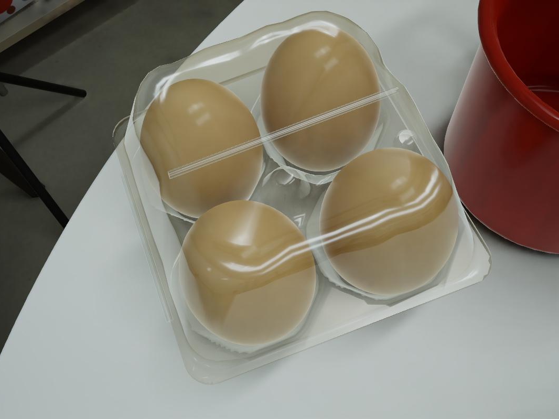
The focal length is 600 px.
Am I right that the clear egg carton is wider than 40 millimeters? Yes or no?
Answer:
Yes.
